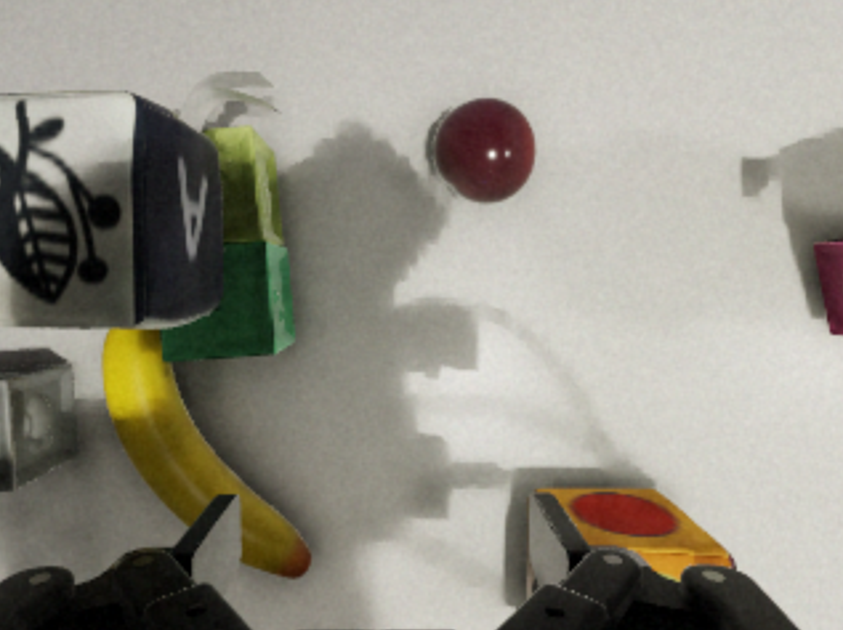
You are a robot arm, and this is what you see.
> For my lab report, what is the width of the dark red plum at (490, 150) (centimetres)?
Approx. 5.1 cm.
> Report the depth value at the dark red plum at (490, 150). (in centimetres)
Approx. 26.4 cm.
